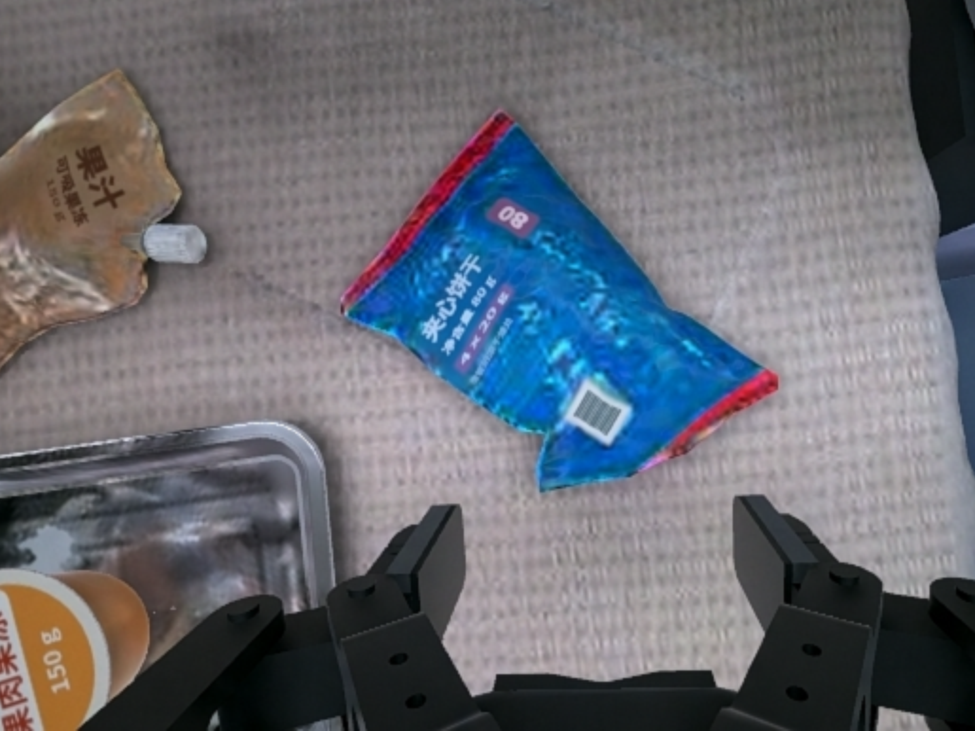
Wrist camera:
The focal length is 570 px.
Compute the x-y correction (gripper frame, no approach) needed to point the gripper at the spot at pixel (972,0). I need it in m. 0.182 meters right, 0.197 meters up
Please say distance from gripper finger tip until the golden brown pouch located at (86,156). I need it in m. Approximately 0.325 meters
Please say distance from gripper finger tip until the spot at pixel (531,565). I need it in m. Approximately 0.151 meters
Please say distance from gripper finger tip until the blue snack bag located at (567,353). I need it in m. Approximately 0.123 meters
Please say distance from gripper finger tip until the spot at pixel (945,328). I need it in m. Approximately 0.230 meters
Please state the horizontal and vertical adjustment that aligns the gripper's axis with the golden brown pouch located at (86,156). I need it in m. 0.257 meters left, 0.126 meters up
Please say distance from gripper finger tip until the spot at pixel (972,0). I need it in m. Approximately 0.312 meters
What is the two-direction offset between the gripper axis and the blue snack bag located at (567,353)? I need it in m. 0.012 meters left, 0.031 meters up
